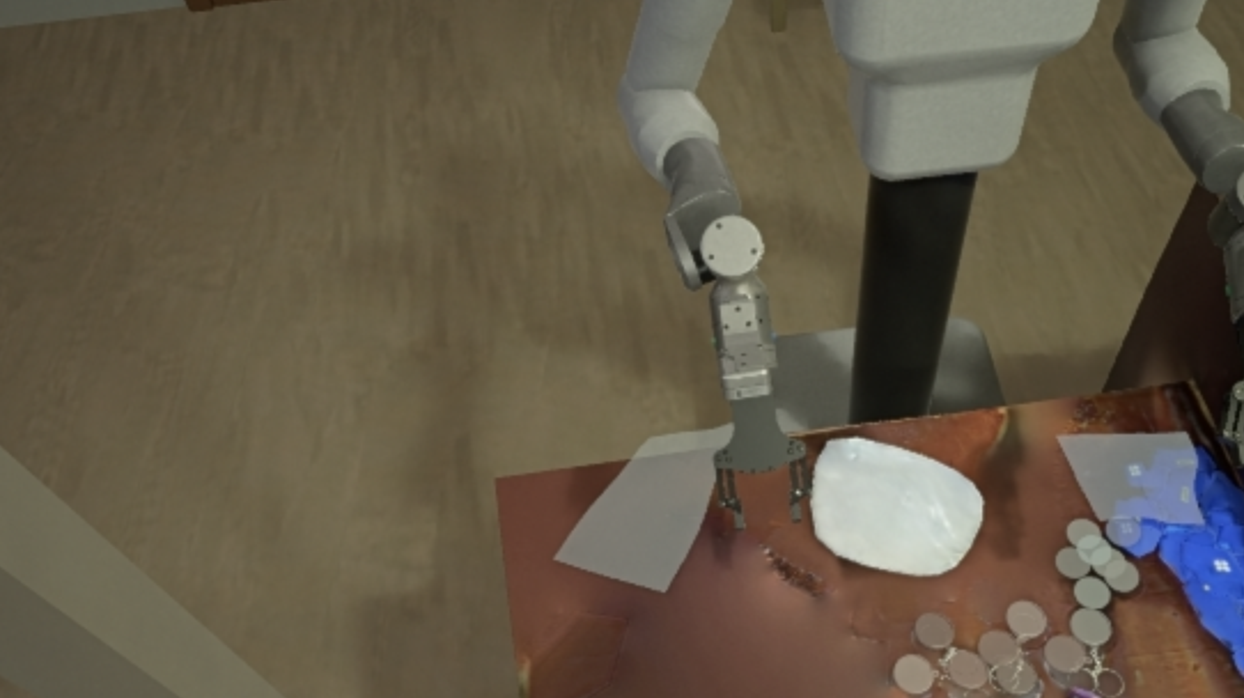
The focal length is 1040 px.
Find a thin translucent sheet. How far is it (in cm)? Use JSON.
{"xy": [1148, 481], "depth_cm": 117.2}
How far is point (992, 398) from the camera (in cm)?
184.3
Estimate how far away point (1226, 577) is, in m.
1.11
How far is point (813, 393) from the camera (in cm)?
187.0
